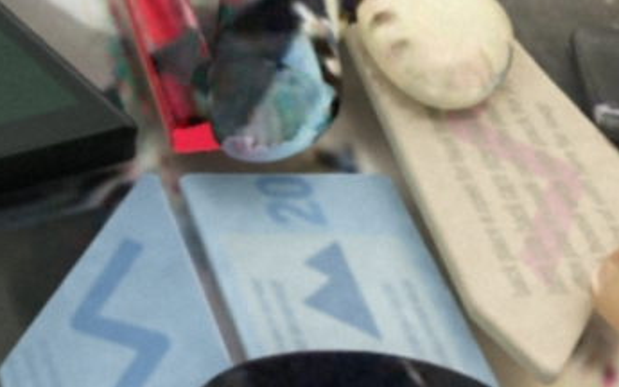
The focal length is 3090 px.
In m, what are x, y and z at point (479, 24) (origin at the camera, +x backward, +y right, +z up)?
(-0.813, 0.045, 0.045)

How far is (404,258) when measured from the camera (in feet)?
2.61

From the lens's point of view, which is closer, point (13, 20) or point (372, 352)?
point (372, 352)

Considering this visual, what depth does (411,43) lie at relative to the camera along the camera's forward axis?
2.641 feet

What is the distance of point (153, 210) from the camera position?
2.632ft

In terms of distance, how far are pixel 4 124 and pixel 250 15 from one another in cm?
7.0

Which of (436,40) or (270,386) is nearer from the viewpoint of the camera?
(270,386)

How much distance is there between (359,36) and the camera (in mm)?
818

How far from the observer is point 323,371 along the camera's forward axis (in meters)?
0.75

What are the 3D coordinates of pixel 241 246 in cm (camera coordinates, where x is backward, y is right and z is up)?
(-79.6, -1.8, -1.4)

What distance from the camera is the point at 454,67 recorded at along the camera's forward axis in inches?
31.65

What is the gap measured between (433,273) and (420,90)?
48 millimetres

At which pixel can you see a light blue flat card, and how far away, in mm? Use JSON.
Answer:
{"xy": [140, 341], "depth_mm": 780}

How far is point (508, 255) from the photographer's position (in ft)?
2.58

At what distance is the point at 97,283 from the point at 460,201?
0.10 m

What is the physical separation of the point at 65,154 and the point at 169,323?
5.4cm

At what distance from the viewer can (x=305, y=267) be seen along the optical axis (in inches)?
31.22

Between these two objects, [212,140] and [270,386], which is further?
[212,140]
